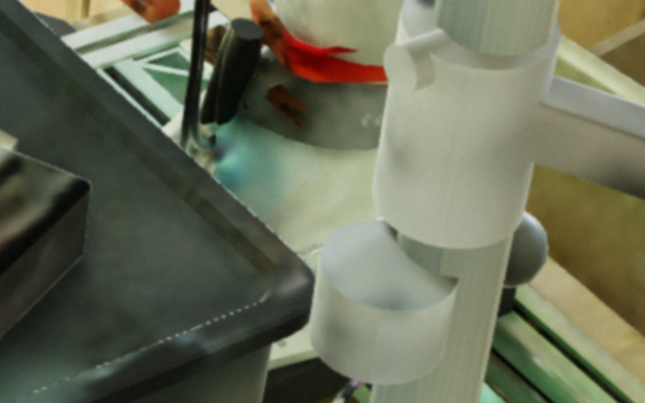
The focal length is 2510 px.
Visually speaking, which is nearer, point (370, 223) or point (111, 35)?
point (370, 223)

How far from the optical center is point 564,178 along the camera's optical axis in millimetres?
1490

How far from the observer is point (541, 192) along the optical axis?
151.0 centimetres

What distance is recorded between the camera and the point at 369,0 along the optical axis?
1234mm

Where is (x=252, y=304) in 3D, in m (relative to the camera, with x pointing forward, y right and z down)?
(1.136, -0.032, 0.046)

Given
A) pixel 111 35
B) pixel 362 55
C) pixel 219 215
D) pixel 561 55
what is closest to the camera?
pixel 219 215

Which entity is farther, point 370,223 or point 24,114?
point 24,114

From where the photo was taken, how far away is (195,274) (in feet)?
3.764

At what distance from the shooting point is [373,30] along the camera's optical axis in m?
1.244

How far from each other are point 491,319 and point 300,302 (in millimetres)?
299

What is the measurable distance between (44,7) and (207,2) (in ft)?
3.332

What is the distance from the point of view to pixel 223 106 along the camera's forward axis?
1.289m

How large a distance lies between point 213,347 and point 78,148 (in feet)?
0.515

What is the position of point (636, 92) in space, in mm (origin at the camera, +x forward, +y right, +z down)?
(1432, 179, -62)

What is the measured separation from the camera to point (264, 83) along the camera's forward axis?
1.272 metres

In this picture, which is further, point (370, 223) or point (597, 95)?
point (370, 223)

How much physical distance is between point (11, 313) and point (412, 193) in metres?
0.339

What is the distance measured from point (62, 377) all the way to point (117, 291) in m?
0.063

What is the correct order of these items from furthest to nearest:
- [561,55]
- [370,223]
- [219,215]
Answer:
[561,55]
[219,215]
[370,223]

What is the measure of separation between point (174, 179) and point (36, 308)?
11.3cm

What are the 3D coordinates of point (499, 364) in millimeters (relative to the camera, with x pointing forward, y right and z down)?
(1389, 98, 90)

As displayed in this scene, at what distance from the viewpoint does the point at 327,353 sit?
0.823 metres

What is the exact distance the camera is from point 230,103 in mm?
1286
